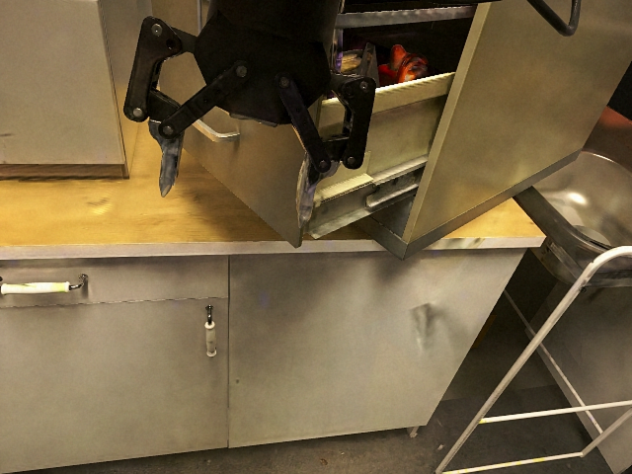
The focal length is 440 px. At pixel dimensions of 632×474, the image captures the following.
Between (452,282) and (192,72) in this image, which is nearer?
(192,72)

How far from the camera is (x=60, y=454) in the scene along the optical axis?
3.606ft

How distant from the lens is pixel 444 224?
30.60 inches

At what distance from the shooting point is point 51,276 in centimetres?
72.9

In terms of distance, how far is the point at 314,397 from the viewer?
1133 millimetres

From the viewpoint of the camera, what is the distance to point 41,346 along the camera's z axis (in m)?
0.834

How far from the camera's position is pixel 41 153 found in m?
0.736

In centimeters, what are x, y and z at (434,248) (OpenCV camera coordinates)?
(22.1, 2.1, 82.1)

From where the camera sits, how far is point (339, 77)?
277mm

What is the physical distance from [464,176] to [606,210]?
29.20 inches

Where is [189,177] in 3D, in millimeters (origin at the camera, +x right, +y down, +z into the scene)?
(-247, -116, 853)

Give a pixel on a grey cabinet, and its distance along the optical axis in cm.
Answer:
[133,384], 96.4 cm

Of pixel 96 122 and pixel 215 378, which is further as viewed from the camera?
pixel 215 378

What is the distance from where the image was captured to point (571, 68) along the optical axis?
0.768 meters

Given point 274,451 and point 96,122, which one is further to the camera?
point 274,451

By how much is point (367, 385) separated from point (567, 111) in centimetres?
78.6

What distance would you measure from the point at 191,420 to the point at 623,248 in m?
1.016

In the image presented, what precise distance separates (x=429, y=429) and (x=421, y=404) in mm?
273
